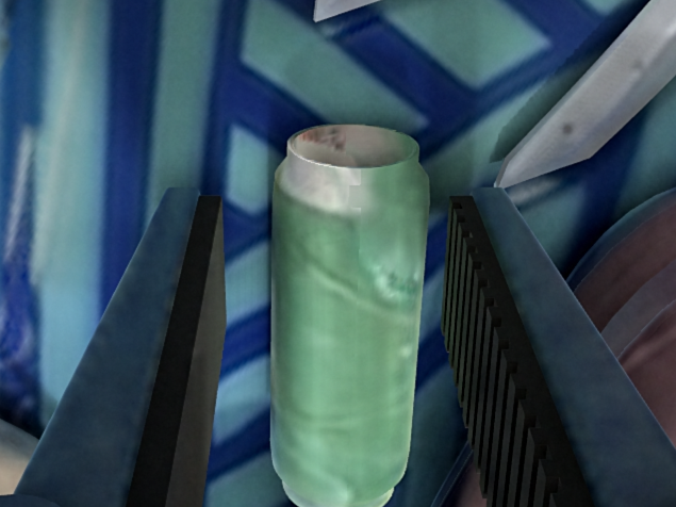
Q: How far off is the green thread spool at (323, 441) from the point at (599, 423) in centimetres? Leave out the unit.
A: 6.3
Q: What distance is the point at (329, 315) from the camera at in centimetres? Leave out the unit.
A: 13.3
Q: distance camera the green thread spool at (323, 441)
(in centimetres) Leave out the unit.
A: 14.2
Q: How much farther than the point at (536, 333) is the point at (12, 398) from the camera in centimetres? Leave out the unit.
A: 5.7
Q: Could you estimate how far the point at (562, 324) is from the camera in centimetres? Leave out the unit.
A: 10.0
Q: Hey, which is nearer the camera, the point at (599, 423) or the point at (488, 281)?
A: point at (599, 423)
